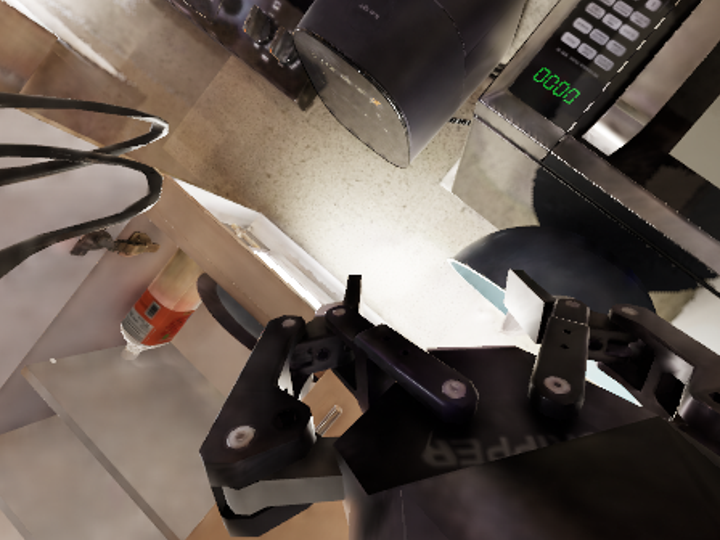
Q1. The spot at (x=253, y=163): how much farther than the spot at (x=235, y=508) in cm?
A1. 70.3 cm.

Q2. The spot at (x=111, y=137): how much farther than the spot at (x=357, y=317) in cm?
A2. 75.6 cm.

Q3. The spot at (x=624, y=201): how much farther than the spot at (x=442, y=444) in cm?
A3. 19.3 cm.

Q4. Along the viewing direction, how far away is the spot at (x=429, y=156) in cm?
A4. 67.4 cm.

